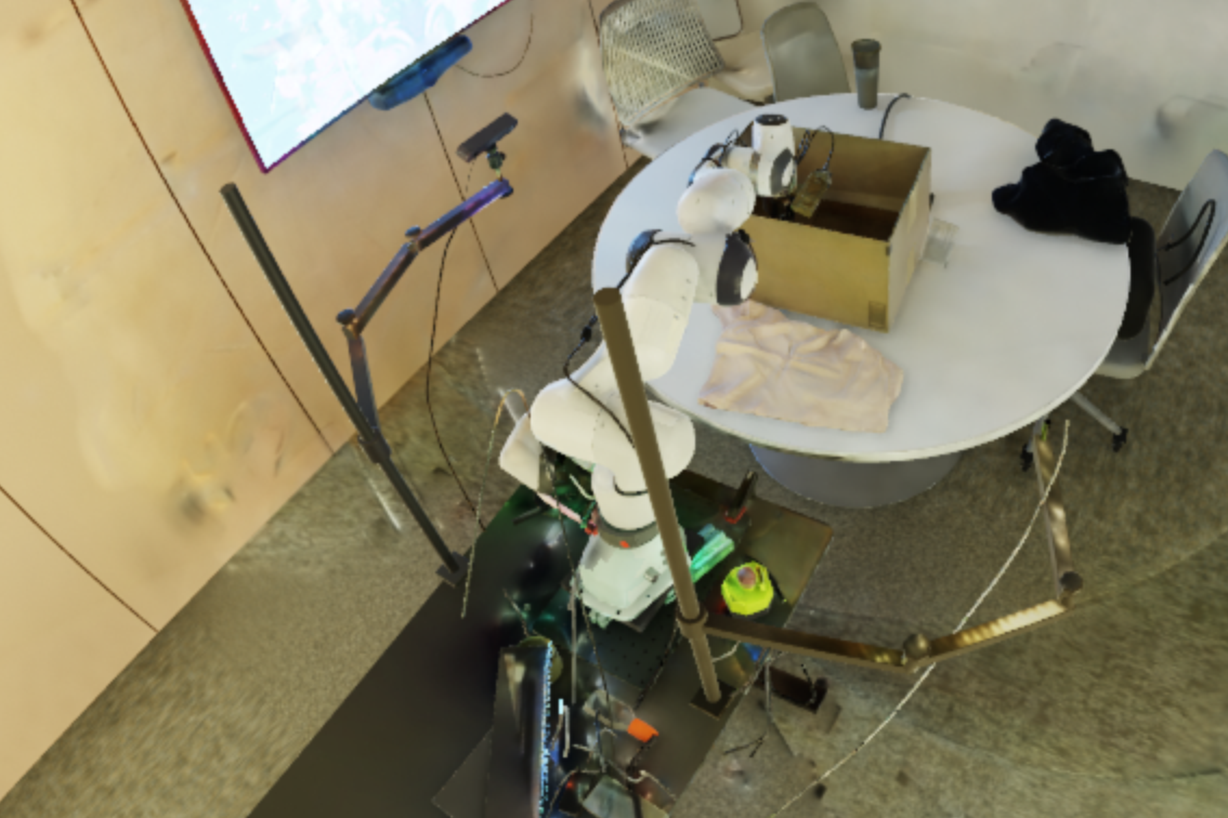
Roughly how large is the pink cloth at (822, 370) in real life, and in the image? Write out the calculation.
True size ≈ 40.9 cm
Edges: (717, 351), (900, 385)
Size in pixels = √((900 − 717)² + (385 − 351)²) = 186 px
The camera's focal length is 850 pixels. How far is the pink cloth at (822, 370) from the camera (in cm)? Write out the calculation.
Depth = focal length × true size ÷ size in pixels = 850 × 40.9 ÷ 186 = 186.9 cm
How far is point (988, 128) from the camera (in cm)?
231.0
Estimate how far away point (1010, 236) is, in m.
1.959
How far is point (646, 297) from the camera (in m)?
1.254
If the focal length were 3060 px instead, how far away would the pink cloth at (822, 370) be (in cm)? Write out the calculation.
Depth = focal length × true size ÷ size in pixels = 3060 × 40.9 ÷ 186 = 672.9 cm
